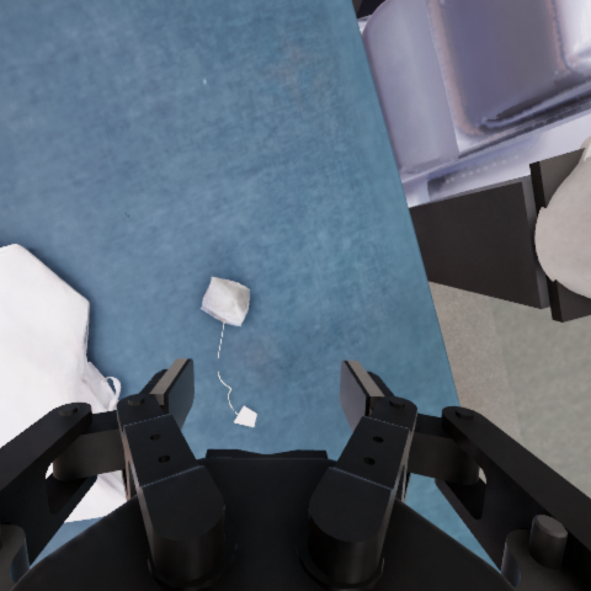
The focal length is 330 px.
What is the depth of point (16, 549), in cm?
6.3
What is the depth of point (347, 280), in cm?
35.2
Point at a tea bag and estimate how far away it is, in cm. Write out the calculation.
Pixel: (218, 301)
Edge pixels: (205, 294), (248, 308)
Apparent size = sqrt((248 - 205)^2 + (308 - 294)^2) = 45 px
Physical size ≈ 4.6 cm
Depth = focal length * physical size / apparent size = 330 * 4.6 / 45 = 33.7 cm
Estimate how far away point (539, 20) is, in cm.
31.5
